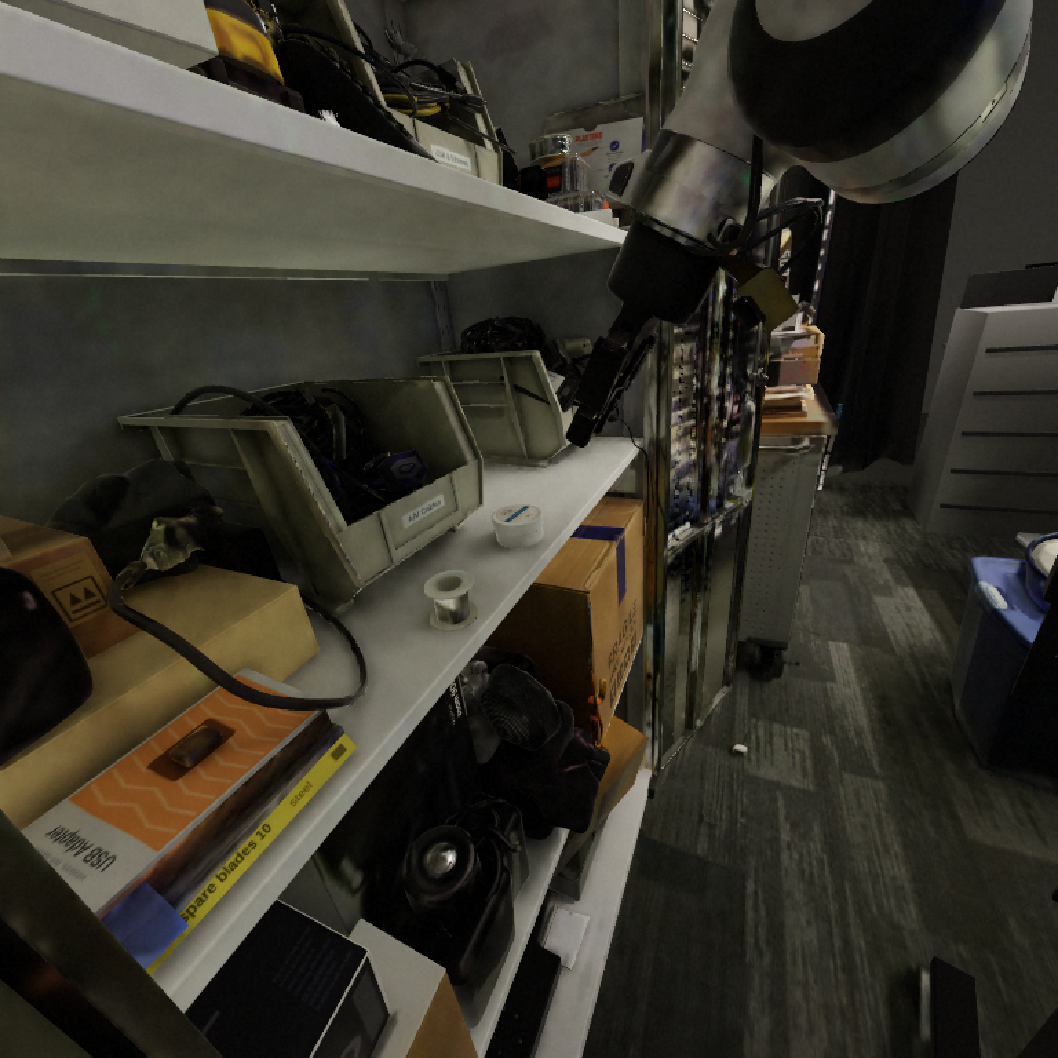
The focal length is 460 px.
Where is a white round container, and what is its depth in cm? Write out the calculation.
Location: (522, 531)
Edges: (493, 526), (542, 526)
Size in the image = 542 - 493 = 49 px
Actual size ≈ 5.3 cm
Depth = focal length × actual size / size in the image = 460 × 5.3 / 49 = 49.8 cm
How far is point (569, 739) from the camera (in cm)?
66.0
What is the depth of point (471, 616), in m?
0.39
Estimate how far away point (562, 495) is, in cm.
63.4
